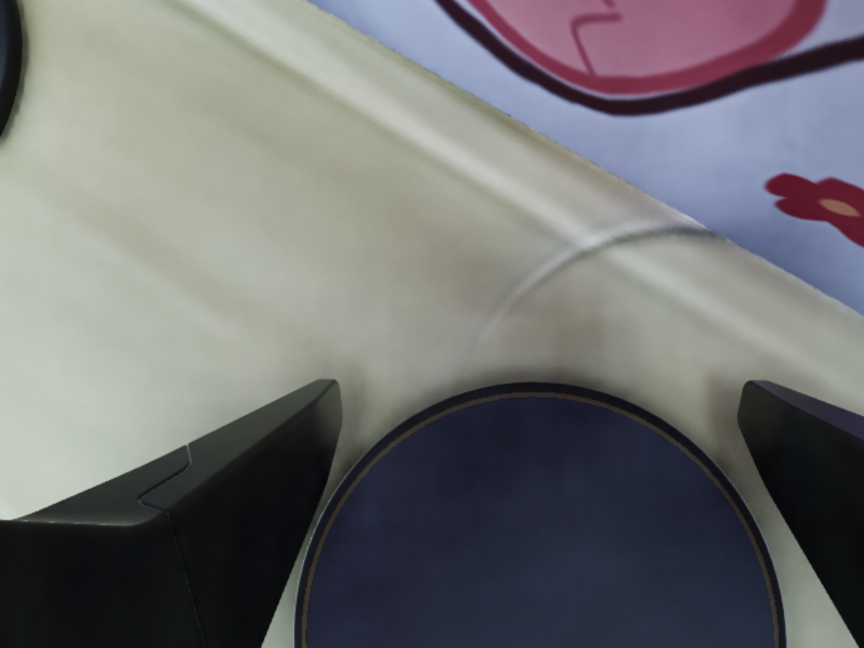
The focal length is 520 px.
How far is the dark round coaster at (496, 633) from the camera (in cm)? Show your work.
Real size ~ 11.0 cm
Opposite edges: (297, 592), (781, 592)
Size in pixels = 781 - 297 = 484 px
Depth = focal length * real size / size in pixels = 520 * 11.0 / 484 = 11.8 cm
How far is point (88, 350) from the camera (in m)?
0.134
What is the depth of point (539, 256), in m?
0.132
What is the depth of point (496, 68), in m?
0.133
